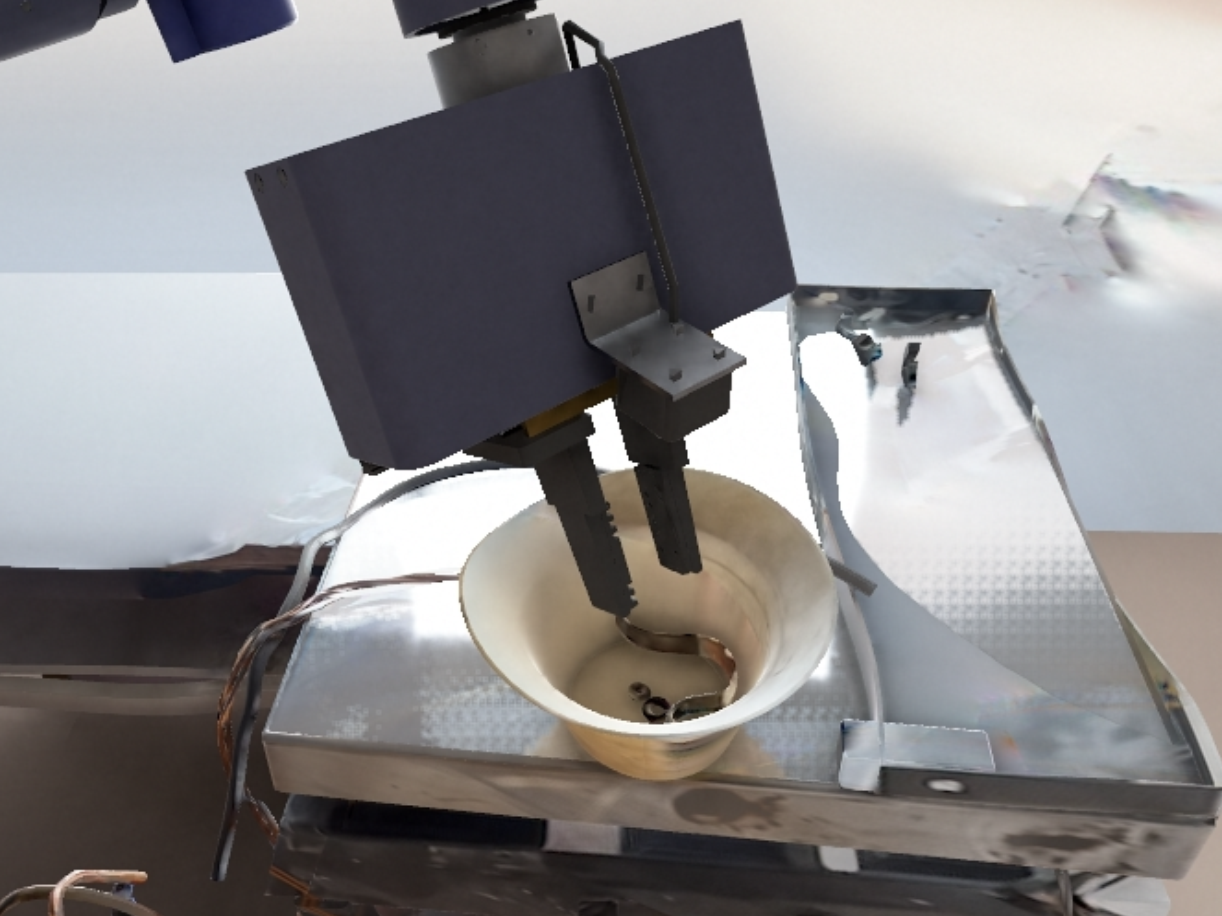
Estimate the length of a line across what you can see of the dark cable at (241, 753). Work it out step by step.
Physical size ≈ 13.0 cm
Edges: (210, 878), (271, 634)
Apparent size = √((271 − 210)² + (878 − 634)²) = 252 px
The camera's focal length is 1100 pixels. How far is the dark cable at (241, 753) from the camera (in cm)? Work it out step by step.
Depth = focal length × physical size / apparent size = 1100 × 13.0 / 252 = 56.7 cm
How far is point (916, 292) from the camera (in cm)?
75.6
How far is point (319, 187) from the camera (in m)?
0.260
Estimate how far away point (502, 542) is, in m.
0.474
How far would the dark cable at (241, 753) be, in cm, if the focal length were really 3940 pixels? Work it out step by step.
Depth = focal length × physical size / apparent size = 3940 × 13.0 / 252 = 203.3 cm
